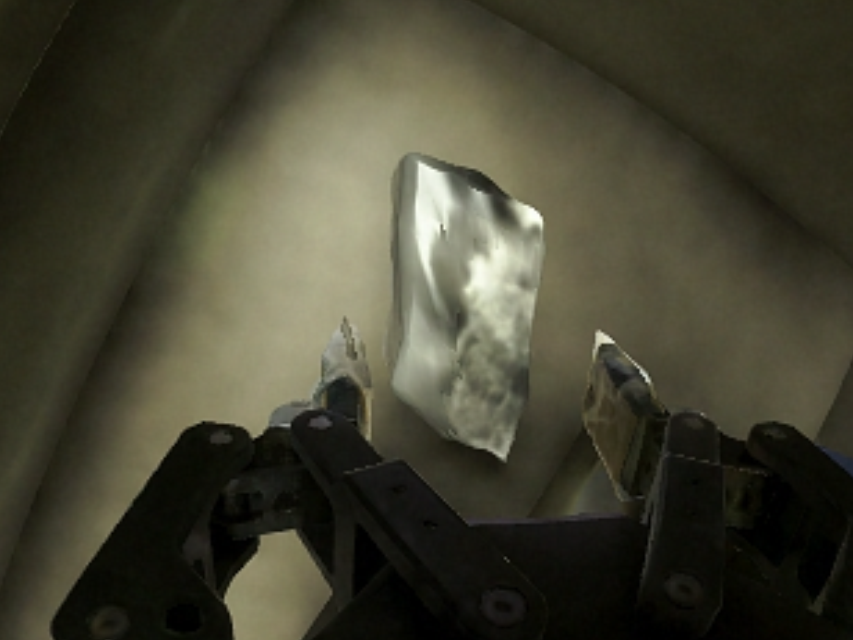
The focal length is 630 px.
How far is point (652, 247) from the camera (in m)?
0.252
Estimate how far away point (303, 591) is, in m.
0.264
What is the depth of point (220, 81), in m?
0.230
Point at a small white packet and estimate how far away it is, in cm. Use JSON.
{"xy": [461, 217], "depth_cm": 17.9}
